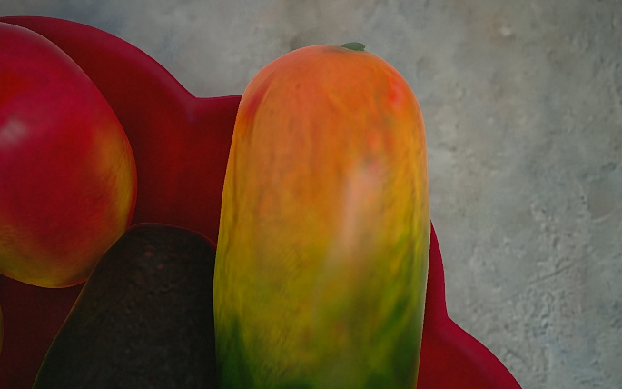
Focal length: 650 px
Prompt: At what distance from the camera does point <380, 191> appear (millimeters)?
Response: Approximately 131 millimeters

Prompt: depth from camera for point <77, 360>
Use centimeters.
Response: Approximately 15.2 centimeters

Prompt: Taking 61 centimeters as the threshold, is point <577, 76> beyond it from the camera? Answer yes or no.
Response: No

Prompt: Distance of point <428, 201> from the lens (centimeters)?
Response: Approximately 14.3 centimeters

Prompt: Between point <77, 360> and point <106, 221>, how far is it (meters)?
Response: Approximately 0.034 meters

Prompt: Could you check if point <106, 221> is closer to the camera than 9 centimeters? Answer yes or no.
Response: No

